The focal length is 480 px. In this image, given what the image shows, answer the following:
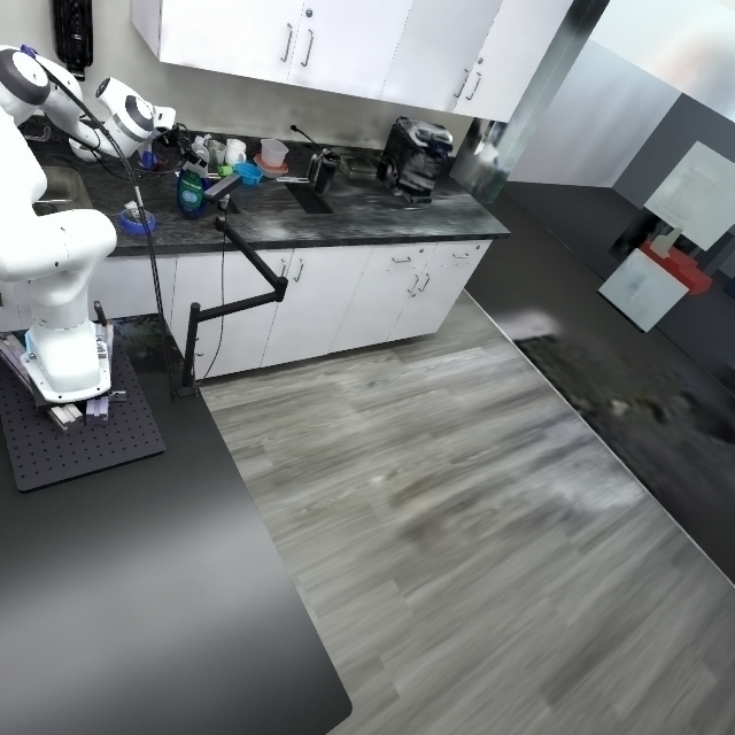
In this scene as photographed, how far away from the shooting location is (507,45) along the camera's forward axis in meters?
2.092

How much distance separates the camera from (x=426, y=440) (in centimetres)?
263.8

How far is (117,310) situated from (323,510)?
45.81 inches

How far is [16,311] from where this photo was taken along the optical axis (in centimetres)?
153.5

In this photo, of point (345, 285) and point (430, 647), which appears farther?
point (345, 285)

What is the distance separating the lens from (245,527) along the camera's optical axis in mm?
1159

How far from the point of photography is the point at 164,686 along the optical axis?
0.906 m

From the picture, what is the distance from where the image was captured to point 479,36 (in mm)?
1987

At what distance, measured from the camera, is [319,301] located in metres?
2.285

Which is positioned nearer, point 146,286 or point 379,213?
point 146,286

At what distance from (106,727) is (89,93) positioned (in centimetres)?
189.9

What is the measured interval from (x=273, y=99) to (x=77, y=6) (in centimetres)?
79.0

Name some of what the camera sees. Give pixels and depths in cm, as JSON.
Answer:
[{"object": "coffee machine", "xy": [415, 159], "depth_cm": 240.1}, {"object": "base cabinet door", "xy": [300, 309], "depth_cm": 225.4}, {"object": "wall cupboard door", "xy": [443, 48], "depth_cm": 194.5}, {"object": "kitchen drawer", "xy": [418, 258], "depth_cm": 245.1}]

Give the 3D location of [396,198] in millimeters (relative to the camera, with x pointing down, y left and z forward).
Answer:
(-871, -151, 2492)

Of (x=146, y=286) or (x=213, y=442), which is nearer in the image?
(x=213, y=442)

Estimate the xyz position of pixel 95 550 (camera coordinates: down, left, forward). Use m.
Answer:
(0.384, 0.570, 1.017)

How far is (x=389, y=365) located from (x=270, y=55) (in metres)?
1.740

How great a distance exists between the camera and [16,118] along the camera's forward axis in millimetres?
1002
